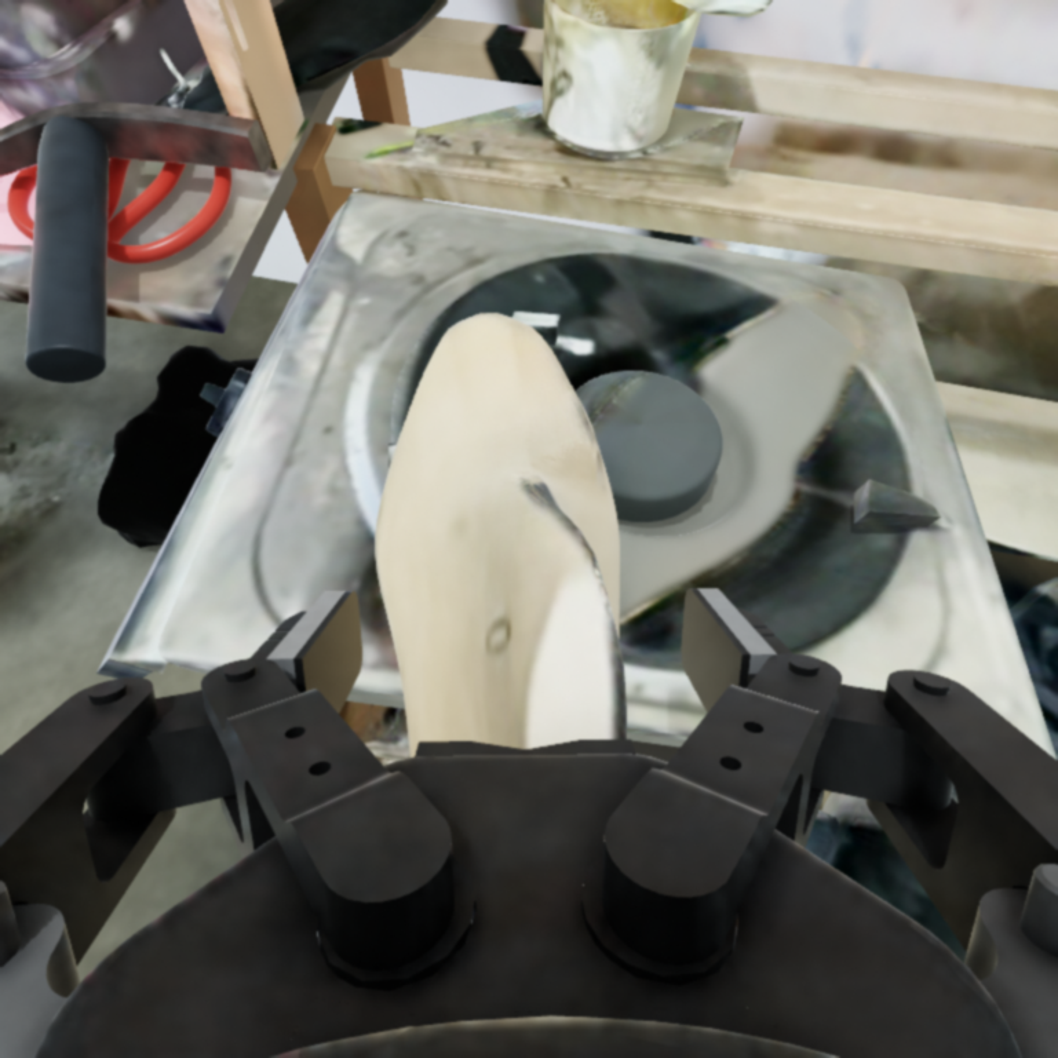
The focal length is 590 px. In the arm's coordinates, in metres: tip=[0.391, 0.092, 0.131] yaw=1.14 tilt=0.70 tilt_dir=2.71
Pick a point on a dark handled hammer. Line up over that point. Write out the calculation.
Dark handled hammer: at (79, 197)
Where the gripper would land: (521, 663)
Gap right in the picture ≈ -0.211 m
Gap up in the picture ≈ 0.222 m
Picture right, in the arm's axes = (cos(yaw), sin(yaw)) = (cos(1.14), sin(1.14)) = (0.418, 0.909)
Picture up, in the arm's axes = (-sin(yaw), cos(yaw)) = (-0.909, 0.418)
Move = gap right · picture right + gap up · picture up = -0.211 · (0.418, 0.909) + 0.222 · (-0.909, 0.418) = (-0.290, -0.099) m
New position = tip + move = (0.391, 0.092) + (-0.290, -0.099) = (0.101, -0.007) m
Length of the move = √((-0.290)² + (-0.099)²) = 0.306 m
Lined up already (within 0.02 m)? 0.306 ≥ 0.02, so no
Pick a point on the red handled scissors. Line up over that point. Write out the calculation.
Red handled scissors: at (123, 219)
Where the gripper would land: (521, 663)
Gap right in the picture ≈ -0.211 m
Gap up in the picture ≈ 0.241 m
Picture right, in the arm's axes = (cos(yaw), sin(yaw)) = (cos(1.14), sin(1.14)) = (0.418, 0.909)
Picture up, in the arm's axes = (-sin(yaw), cos(yaw)) = (-0.909, 0.418)
Move = gap right · picture right + gap up · picture up = -0.211 · (0.418, 0.909) + 0.241 · (-0.909, 0.418) = (-0.307, -0.091) m
New position = tip + move = (0.391, 0.092) + (-0.307, -0.091) = (0.084, 0.001) m
Length of the move = √((-0.307)² + (-0.091)²) = 0.320 m
Lined up already (within 0.02 m)? 0.320 ≥ 0.02, so no
